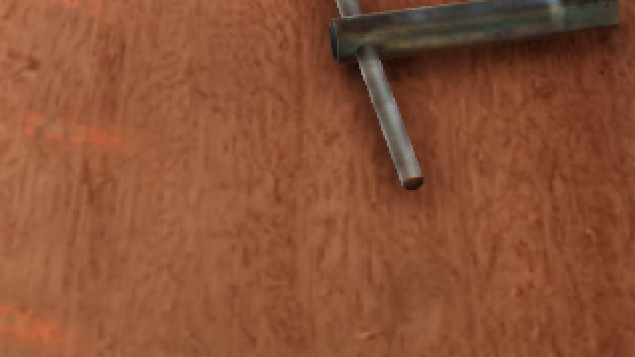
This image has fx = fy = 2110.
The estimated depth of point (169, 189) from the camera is four hundred ninety-four millimetres.
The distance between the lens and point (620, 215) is four hundred eighty-seven millimetres.
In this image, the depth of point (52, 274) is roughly four hundred seventy millimetres.
